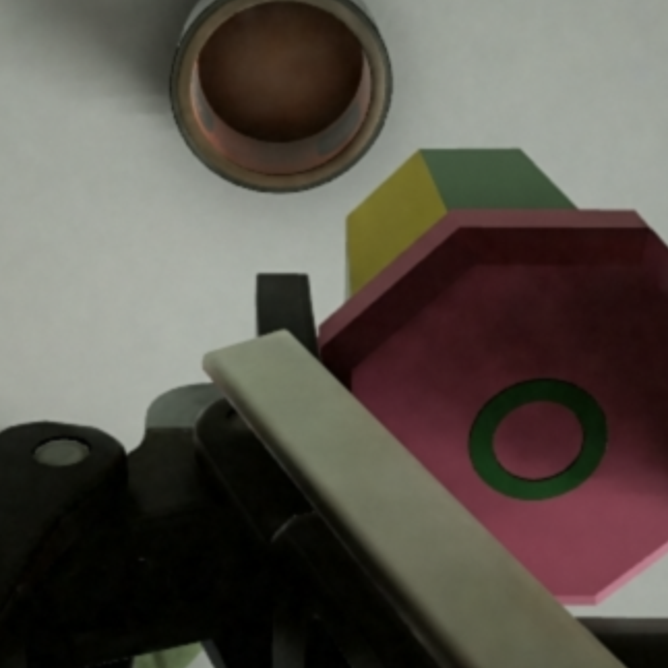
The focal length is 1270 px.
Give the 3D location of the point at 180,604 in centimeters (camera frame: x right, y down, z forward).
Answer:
(-1.5, 2.6, 12.2)

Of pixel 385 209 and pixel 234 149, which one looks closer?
pixel 385 209

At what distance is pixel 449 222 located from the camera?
140 mm

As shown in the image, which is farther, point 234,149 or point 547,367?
point 234,149

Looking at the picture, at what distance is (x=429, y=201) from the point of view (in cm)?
16.5

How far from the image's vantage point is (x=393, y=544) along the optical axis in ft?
0.30

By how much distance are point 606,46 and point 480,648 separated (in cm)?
23.0

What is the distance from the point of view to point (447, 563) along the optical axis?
9.0cm

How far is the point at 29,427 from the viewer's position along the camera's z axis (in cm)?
12.1

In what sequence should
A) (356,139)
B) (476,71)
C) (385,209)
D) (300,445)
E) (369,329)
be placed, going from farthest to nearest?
(476,71)
(356,139)
(385,209)
(369,329)
(300,445)

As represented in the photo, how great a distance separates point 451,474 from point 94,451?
4.7cm

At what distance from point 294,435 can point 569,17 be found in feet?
0.67

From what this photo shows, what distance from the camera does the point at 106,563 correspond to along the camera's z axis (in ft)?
0.38

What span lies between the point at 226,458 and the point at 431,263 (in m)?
0.04

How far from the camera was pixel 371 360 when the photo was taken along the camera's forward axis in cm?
14.0

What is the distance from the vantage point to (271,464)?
0.12m

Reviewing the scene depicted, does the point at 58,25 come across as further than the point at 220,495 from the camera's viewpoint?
Yes

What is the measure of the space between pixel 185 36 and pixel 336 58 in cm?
4.3

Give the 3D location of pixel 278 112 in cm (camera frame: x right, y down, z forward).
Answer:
(-1.3, -5.1, 29.2)

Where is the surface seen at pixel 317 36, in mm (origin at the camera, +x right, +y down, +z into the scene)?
(-4, -67, 285)

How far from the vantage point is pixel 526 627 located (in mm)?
84

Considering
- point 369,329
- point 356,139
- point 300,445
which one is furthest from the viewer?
point 356,139

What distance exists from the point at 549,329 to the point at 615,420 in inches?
0.56
